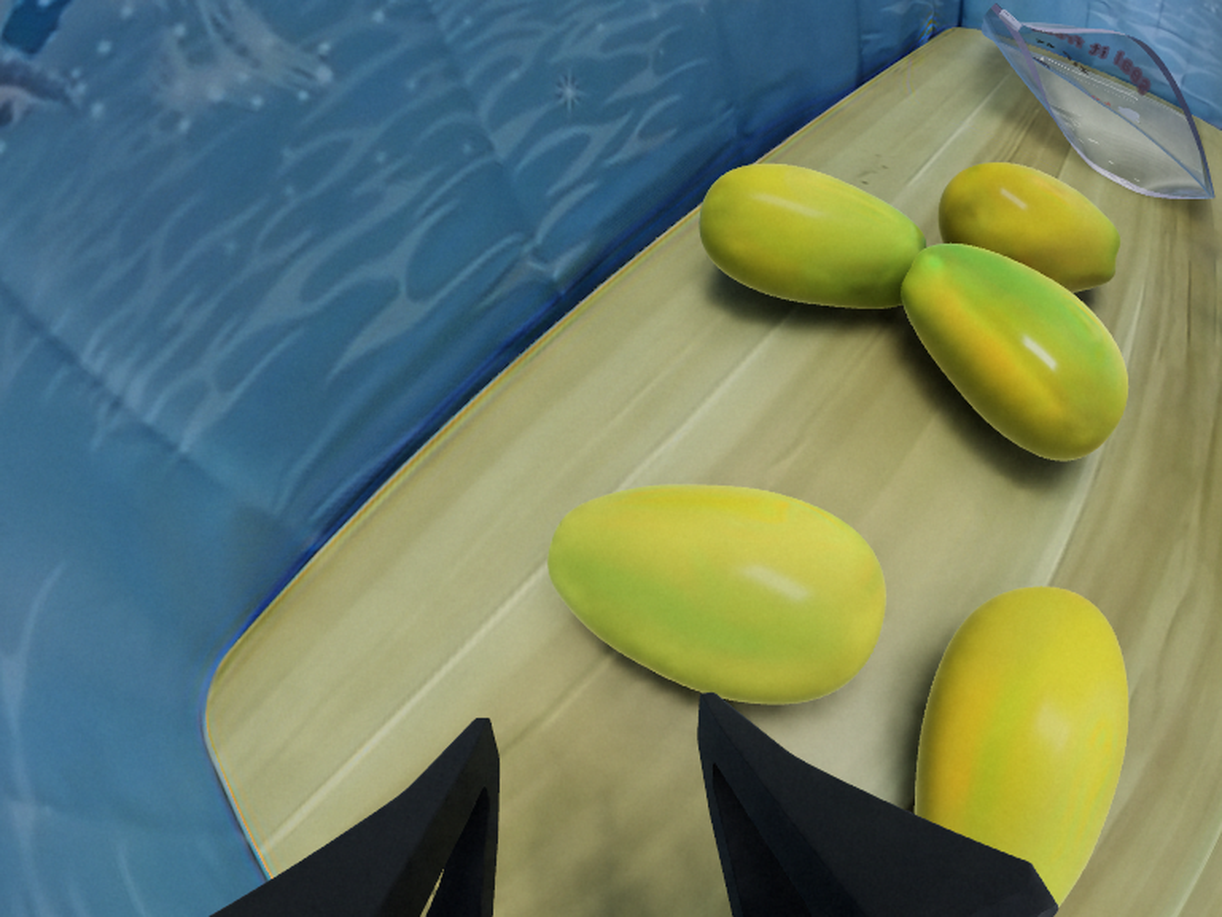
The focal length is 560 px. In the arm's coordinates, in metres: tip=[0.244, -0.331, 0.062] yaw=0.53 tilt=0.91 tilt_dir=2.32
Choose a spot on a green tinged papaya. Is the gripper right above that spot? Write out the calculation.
Green tinged papaya: at (1074, 390)
Spot straight below the gripper: (669, 744)
Offset right in the image ≈ 0.168 m
Offset up in the image ≈ 0.078 m
Image right, in the arm's axes = (cos(yaw), sin(yaw)) = (cos(0.53), sin(0.53)) = (0.863, 0.506)
Image up, in the arm's axes = (-sin(yaw), cos(yaw)) = (-0.506, 0.863)
Move = offset right × image right + offset up × image up = 0.168 × (0.863, 0.506) + 0.078 × (-0.506, 0.863) = (0.106, 0.152) m
Target = tip + move = (0.244, -0.331) + (0.106, 0.152) = (0.350, -0.179) m
Length of the move = √(0.106² + 0.152²) = 0.185 m
Lined up (within 0.02 m)? 0.185 ≥ 0.02, so no
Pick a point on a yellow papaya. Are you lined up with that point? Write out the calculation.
Yellow papaya: at (799, 575)
Spot straight below the gripper: (669, 744)
Offset right in the image ≈ 0.049 m
Offset up in the image ≈ 0.035 m
Image right, in the arm's axes = (cos(yaw), sin(yaw)) = (cos(0.53), sin(0.53)) = (0.863, 0.506)
Image up, in the arm's axes = (-sin(yaw), cos(yaw)) = (-0.506, 0.863)
Move = offset right × image right + offset up × image up = 0.049 × (0.863, 0.506) + 0.035 × (-0.506, 0.863) = (0.025, 0.055) m
Target = tip + move = (0.244, -0.331) + (0.025, 0.055) = (0.269, -0.276) m
Length of the move = √(0.025² + 0.055²) = 0.060 m
Lined up (within 0.02 m)? 0.060 ≥ 0.02, so no
